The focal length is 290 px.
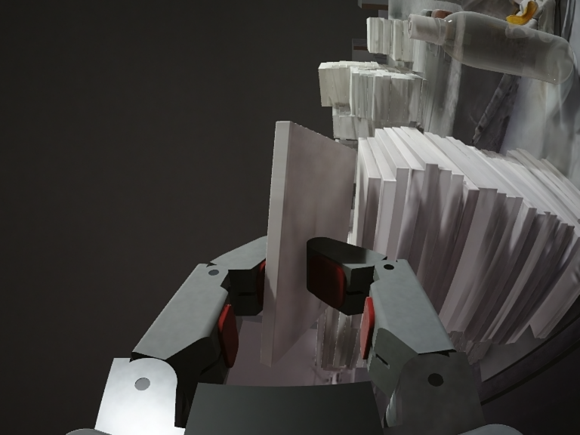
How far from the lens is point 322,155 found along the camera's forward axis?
194 millimetres

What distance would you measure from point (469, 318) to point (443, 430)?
8.48 inches

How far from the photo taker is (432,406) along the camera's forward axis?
0.069 metres

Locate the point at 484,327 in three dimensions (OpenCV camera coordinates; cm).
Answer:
(18.6, 10.5, 21.9)

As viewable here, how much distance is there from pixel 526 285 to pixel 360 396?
23.8 cm

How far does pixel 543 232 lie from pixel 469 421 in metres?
0.185

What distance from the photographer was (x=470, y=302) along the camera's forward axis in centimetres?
21.9

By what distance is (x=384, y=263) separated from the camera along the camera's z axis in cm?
15.4

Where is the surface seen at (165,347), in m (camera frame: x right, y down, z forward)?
(-0.049, 0.051, 0.098)

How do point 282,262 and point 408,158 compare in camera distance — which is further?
point 408,158

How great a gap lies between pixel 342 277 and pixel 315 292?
0.104 ft

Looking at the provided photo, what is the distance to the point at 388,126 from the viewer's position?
1.146 metres

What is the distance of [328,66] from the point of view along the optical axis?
1061 millimetres

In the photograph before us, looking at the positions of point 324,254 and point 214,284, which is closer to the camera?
point 214,284

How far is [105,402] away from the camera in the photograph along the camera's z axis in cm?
6.9

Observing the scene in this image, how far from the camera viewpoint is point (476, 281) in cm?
20.5

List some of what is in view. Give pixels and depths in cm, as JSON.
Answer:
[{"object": "white tile", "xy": [306, 203], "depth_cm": 18.2}]

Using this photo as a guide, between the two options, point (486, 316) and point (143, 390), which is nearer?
point (143, 390)
